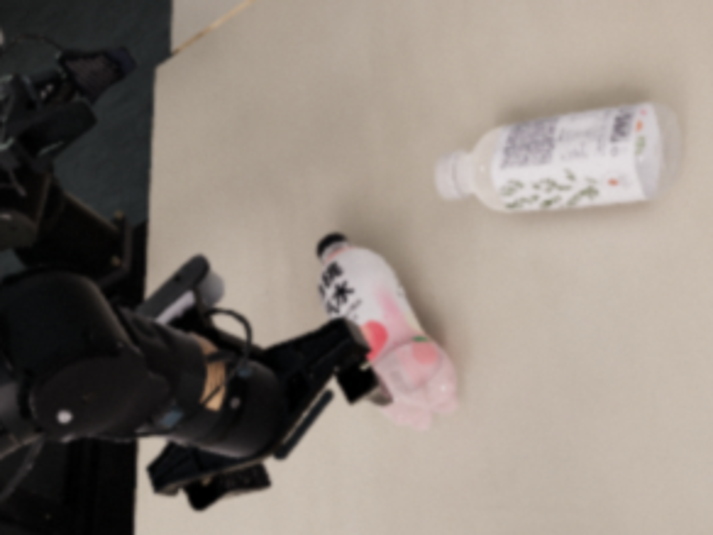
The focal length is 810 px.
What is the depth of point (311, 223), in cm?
81.7
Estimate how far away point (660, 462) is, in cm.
52.6
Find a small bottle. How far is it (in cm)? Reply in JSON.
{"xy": [589, 152], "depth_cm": 58.5}
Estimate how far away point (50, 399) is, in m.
0.339
